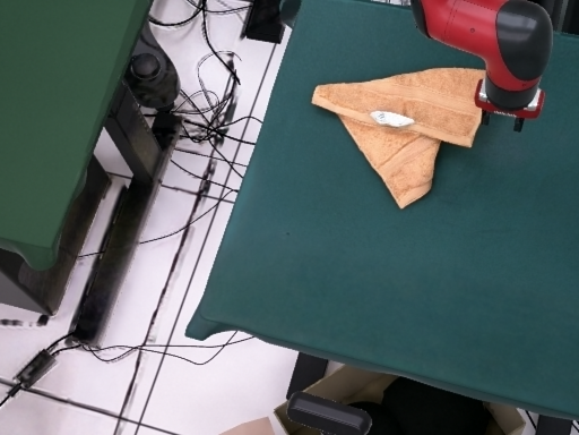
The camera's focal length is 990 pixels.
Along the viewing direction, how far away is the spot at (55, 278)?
approx. 2.46 meters
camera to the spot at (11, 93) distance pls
approx. 1.92 meters
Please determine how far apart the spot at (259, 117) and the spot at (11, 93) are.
approx. 0.88 meters
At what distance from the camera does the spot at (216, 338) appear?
approx. 2.44 meters
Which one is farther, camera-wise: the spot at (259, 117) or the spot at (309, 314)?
the spot at (259, 117)
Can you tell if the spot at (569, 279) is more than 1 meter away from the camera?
yes
